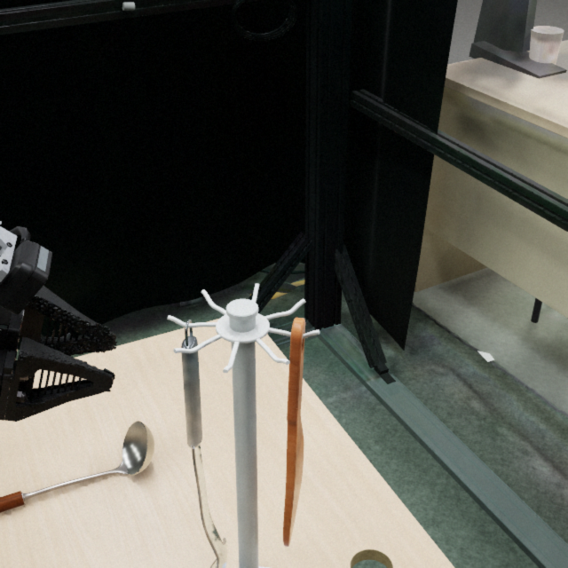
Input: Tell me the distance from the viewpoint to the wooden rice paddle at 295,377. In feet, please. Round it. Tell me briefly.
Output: Close to 2 feet.
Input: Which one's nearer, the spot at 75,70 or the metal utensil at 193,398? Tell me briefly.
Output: The metal utensil at 193,398 is nearer.
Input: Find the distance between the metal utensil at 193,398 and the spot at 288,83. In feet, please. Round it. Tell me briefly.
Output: Somewhere around 6 feet.
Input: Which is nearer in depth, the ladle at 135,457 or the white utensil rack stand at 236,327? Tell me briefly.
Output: The nearer one is the white utensil rack stand.
